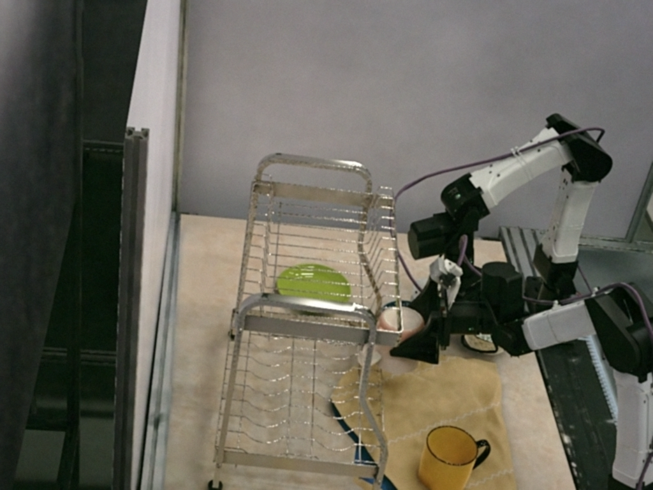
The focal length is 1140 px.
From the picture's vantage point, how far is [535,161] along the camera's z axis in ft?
6.781

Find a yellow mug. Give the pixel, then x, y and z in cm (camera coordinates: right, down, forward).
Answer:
(451, 465), at (20.5, 36.0, 185.6)

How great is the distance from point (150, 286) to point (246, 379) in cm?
31.2

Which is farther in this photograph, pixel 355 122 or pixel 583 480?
pixel 355 122

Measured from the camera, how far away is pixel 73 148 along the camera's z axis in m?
2.338

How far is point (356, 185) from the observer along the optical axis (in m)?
2.528

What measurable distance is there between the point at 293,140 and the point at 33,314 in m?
0.764

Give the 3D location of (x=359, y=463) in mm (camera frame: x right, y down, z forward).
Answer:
(57, 376, 1957)

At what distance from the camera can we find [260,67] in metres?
2.350

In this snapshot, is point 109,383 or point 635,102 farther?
point 109,383

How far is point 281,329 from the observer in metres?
1.674

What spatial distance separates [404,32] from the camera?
2319mm

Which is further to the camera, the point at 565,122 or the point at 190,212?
the point at 190,212

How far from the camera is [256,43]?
231.8 cm

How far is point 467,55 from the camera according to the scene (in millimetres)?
2356

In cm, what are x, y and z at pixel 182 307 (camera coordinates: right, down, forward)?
(-28.3, 12.2, 222.6)

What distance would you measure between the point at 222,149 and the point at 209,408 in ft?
2.188

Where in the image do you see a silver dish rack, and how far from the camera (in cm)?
[277, 326], 167.1 cm

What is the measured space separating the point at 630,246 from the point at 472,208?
706mm
